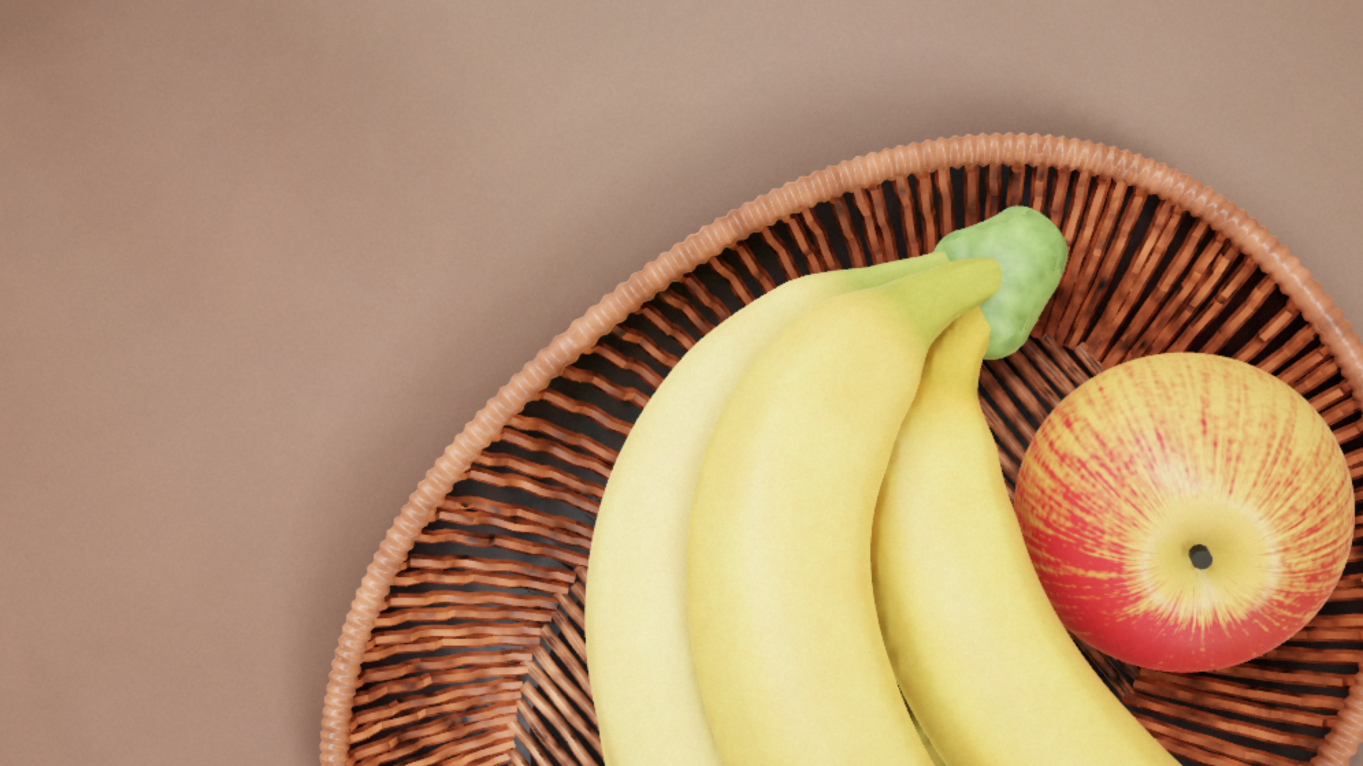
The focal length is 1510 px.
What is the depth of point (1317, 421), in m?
0.33
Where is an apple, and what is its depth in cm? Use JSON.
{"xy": [1256, 489], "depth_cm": 31.7}
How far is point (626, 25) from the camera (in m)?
0.40
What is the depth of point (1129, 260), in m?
0.37
